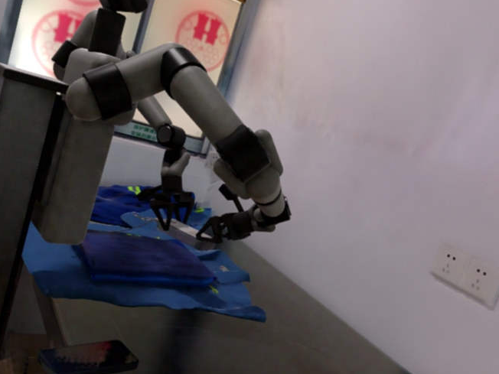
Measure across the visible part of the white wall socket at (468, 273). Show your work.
Real span ≈ 8.7 cm
Endpoints: (461, 290), (476, 258)
Span in the image = sqrt((476 - 461)^2 + (290 - 258)^2) = 35 px
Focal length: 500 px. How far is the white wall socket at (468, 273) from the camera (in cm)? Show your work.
Depth = focal length * real span / span in the image = 500 * 8.7 / 35 = 124.3 cm
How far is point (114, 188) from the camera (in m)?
2.034
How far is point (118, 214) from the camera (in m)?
1.791
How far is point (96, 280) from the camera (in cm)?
122.8
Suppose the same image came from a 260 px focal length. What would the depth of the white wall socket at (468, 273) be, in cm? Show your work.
Depth = focal length * real span / span in the image = 260 * 8.7 / 35 = 64.6 cm
